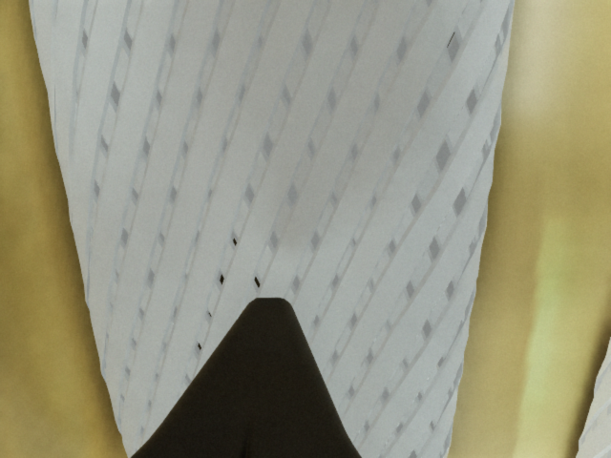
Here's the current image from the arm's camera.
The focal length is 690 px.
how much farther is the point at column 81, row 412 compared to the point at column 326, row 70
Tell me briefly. My estimate is 3.9 cm.
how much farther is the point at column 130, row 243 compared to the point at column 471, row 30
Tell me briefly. My estimate is 2.0 cm.
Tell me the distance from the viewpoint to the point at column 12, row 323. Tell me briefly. The point at column 12, row 323 sits about 10.1 cm away.
